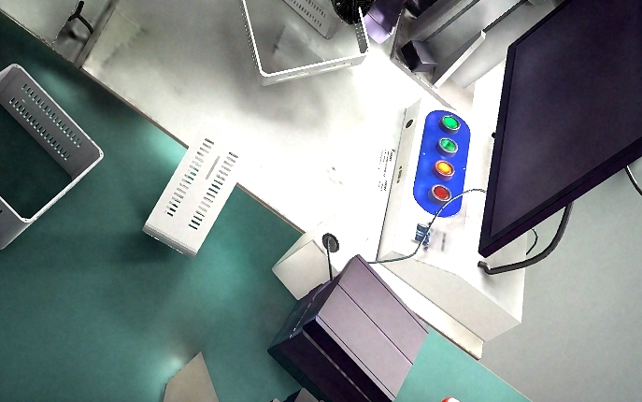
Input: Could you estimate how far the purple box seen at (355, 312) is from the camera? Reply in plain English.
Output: Looks like 3.9 feet.
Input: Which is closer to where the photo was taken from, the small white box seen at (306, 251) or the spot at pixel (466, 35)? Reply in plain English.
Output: It's the small white box seen at (306, 251).
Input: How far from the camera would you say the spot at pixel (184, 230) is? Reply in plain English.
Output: Close to 3.4 feet.
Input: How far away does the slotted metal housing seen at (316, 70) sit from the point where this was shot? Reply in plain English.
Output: It's about 4.5 feet away.
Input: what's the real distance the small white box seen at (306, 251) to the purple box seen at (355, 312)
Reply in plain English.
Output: ~0.3 feet
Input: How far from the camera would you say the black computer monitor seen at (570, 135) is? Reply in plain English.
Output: Its depth is about 4.3 feet.
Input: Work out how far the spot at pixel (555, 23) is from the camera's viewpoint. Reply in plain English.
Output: Its depth is about 5.1 feet.
